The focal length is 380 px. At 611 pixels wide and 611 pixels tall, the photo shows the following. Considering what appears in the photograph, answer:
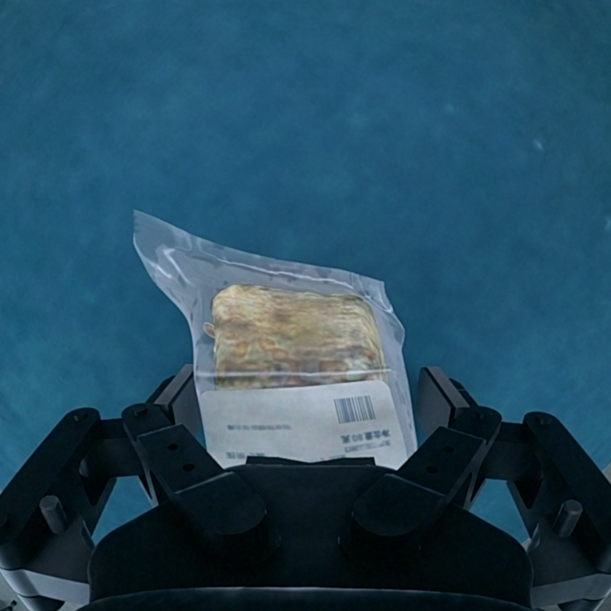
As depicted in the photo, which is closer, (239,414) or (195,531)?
(195,531)

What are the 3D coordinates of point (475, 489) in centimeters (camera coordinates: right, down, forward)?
(4.9, 5.3, 9.2)

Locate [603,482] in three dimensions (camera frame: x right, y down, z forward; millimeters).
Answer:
(69, 41, 61)

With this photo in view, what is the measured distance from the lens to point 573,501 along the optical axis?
5.8 centimetres

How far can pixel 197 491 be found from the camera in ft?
0.196

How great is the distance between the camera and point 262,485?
0.074 m

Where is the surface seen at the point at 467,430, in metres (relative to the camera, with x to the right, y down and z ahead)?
(0.043, 0.034, 0.091)

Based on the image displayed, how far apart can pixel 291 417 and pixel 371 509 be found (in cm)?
6.0

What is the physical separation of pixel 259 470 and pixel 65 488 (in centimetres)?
4.9

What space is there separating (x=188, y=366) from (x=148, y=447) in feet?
0.211

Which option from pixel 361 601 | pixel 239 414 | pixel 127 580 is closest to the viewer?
pixel 361 601

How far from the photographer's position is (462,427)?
92mm

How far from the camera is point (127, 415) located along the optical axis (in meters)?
0.098

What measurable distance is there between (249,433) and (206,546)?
0.205 feet

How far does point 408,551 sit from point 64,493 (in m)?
0.077

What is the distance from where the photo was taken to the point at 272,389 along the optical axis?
0.113 m

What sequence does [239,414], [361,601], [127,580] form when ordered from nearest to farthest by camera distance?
[361,601] < [127,580] < [239,414]

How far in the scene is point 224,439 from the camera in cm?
11.6

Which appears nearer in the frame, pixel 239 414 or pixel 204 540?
pixel 204 540

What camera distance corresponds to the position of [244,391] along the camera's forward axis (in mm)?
115

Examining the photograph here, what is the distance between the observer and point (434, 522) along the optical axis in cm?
5.9

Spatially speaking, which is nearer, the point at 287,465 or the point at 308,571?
the point at 308,571

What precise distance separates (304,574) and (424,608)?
0.035m
